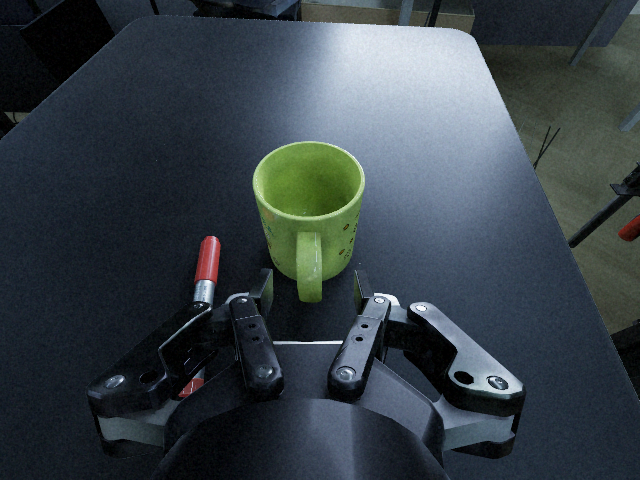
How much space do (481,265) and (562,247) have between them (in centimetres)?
9.2

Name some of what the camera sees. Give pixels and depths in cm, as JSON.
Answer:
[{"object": "yellow green mug", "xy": [317, 182], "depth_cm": 29.0}]

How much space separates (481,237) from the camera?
12.66 inches

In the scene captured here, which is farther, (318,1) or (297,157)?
(318,1)

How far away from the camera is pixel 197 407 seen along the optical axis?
0.304 ft

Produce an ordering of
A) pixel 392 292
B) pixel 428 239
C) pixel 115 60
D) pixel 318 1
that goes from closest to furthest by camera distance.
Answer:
pixel 392 292, pixel 428 239, pixel 115 60, pixel 318 1

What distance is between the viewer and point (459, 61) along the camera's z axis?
0.545 m

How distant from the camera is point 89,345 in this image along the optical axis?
10.03 inches

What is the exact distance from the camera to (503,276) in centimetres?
29.5

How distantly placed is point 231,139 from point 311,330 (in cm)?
28.2

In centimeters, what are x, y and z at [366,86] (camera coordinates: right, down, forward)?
(7.4, -24.6, 49.4)

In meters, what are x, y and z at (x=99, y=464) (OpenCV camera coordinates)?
(-0.149, 0.152, 0.209)

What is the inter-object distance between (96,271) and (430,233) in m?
0.333

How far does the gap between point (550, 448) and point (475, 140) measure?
0.347 m

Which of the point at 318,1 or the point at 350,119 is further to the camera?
the point at 318,1

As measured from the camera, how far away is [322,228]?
220mm

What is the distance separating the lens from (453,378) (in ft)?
0.329

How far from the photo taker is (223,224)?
0.329 metres
